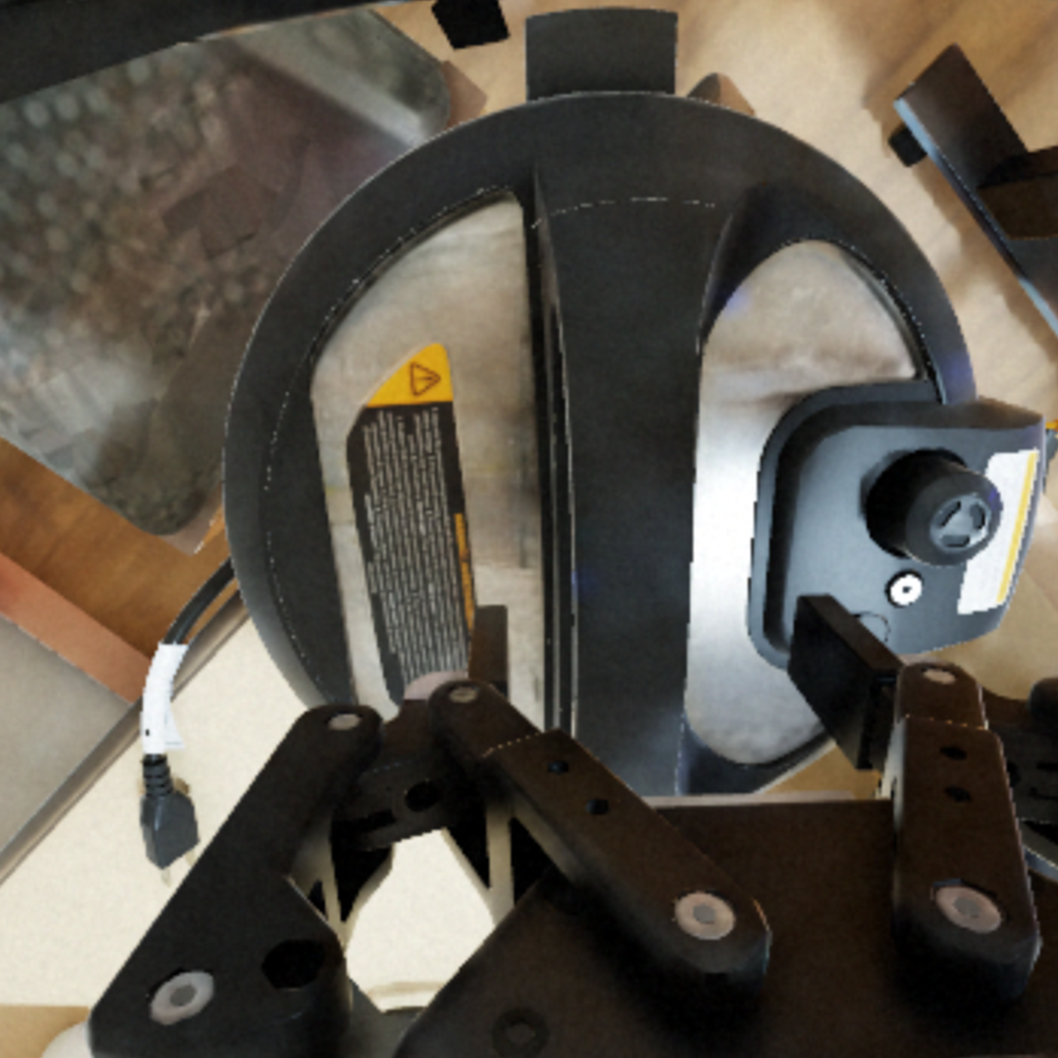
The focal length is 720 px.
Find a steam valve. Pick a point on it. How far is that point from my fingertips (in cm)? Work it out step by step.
Where the fingertips would meet: at (647, 630), depth ≈ 17.0 cm
Steam valve: at (937, 524), depth ≈ 19.9 cm
Forward = object depth - fingertip depth = 19.9 - 17.0 = 2.9 cm
Right of the fingertips ≈ 8.5 cm
Down from the fingertips ≈ -2.7 cm
Straight-line distance = sqrt(forward^2 + right^2 + down^2) = sqrt(2.9^2 + 8.5^2 + (-2.7)^2) = 9.4 cm
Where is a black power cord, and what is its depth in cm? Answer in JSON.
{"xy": [171, 810], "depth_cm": 30.8}
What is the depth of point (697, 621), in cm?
23.9
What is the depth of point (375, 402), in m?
0.21
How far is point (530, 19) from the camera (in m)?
0.21
